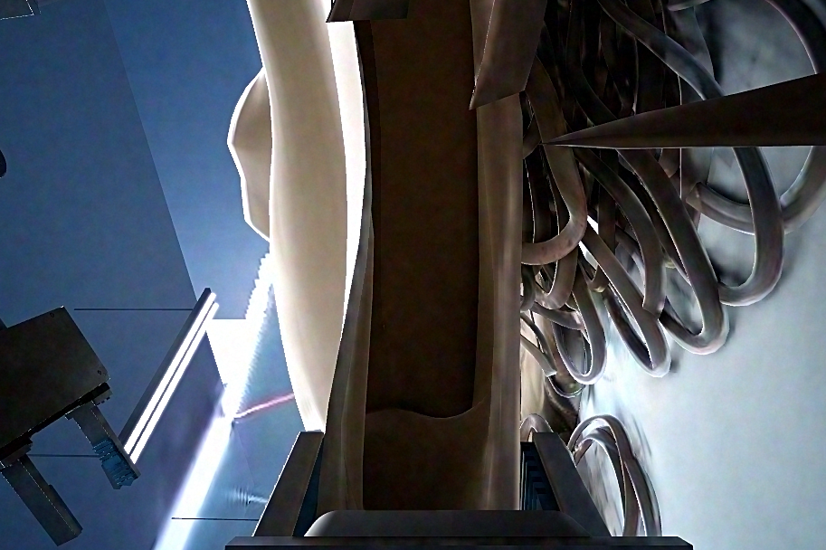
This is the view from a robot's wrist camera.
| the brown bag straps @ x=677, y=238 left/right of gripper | right |
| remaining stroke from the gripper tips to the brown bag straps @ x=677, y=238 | 11 in |
